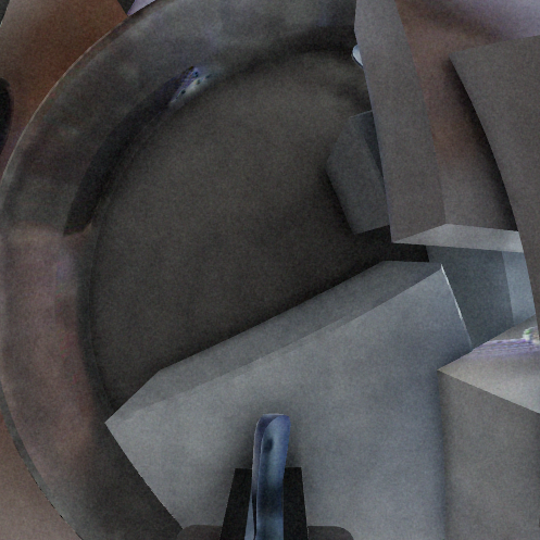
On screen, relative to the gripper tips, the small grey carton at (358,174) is higher.
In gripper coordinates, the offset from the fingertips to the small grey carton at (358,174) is 0.035 m right, 0.117 m up and 0.027 m forward.
